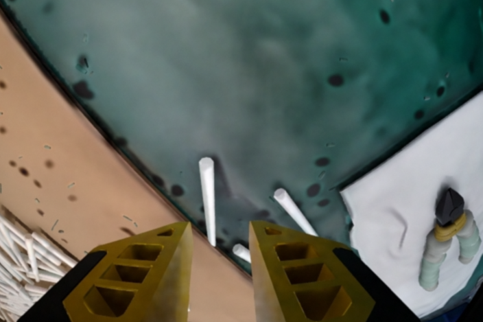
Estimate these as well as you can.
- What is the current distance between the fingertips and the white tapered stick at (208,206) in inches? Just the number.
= 0.8
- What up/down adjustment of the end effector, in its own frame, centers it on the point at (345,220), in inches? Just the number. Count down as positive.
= 0.9
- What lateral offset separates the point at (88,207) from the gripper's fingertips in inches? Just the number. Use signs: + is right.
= -2.6
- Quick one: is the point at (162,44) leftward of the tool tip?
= yes
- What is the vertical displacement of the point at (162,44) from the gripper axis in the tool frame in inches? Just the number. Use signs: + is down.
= -2.5
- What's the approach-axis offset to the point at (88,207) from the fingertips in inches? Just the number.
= 0.8
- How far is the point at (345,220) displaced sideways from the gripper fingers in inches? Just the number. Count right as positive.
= 2.7
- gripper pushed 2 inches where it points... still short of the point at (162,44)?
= no
